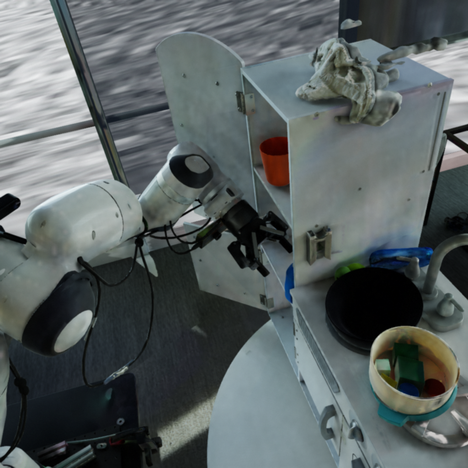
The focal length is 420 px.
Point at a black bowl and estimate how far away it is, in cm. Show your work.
Location: (373, 289)
Opposite edges: (331, 324), (414, 284)
Size in the image = sqrt((414 - 331)**2 + (324 - 284)**2) = 92 px
Real size ~ 17.1 cm
Distance = focal length * real size / size in the image = 420 * 17.1 / 92 = 78.1 cm
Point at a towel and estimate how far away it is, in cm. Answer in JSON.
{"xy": [348, 78], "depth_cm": 63.9}
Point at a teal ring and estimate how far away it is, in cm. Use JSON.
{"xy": [390, 417], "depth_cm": 63.1}
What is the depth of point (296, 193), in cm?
72.7
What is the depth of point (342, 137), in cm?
68.3
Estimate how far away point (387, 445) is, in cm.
62.8
